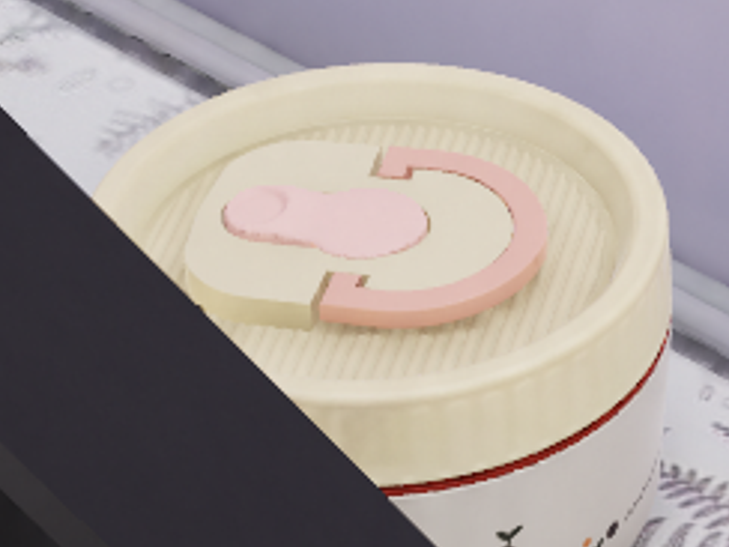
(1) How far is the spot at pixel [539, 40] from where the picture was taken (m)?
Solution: 0.864
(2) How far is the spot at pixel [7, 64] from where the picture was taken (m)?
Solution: 0.862
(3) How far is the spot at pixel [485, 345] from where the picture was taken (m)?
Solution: 0.662
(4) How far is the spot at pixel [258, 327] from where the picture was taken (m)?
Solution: 0.671
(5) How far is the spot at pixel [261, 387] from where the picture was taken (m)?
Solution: 0.326
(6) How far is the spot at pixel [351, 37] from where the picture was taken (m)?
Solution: 0.923
